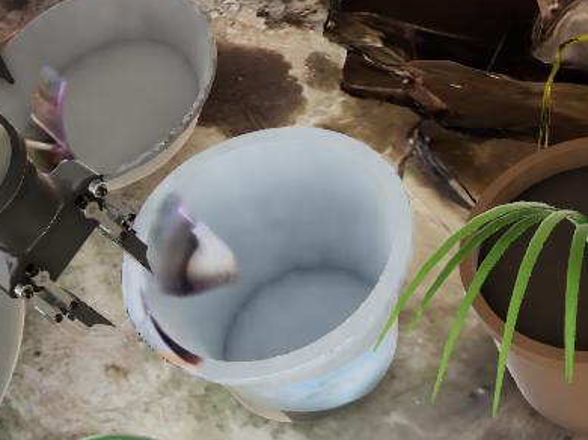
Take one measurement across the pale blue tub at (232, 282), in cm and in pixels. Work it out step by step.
Actual size ≈ 22.0 cm
Edges: (241, 402), (291, 126)
Size in pixels = √((291 - 241)² + (402 - 126)²) = 280 px
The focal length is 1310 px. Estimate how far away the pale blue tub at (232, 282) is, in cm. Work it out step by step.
Depth = focal length · actual size / size in pixels = 1310 · 22.0 / 280 = 102.9 cm
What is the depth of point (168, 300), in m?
1.046
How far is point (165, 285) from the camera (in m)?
1.047
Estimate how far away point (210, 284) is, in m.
1.100
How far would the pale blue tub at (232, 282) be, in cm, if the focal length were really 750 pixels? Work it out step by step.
Depth = focal length · actual size / size in pixels = 750 · 22.0 / 280 = 58.9 cm
